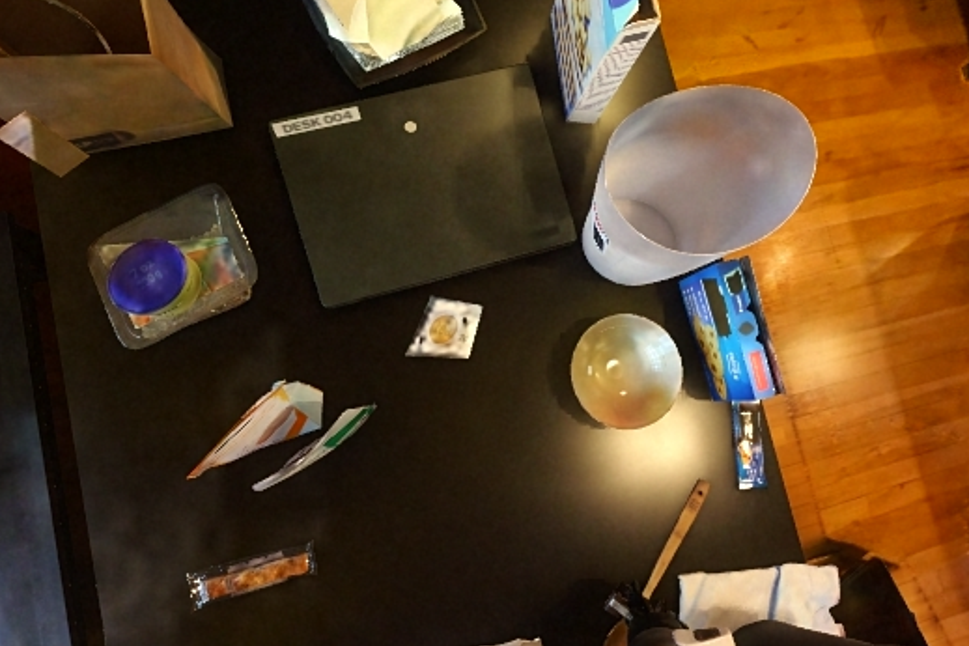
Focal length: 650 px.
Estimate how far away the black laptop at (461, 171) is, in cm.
94.8
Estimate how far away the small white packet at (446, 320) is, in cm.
94.1
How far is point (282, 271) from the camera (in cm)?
92.2
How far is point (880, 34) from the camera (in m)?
2.102
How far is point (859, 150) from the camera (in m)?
2.022
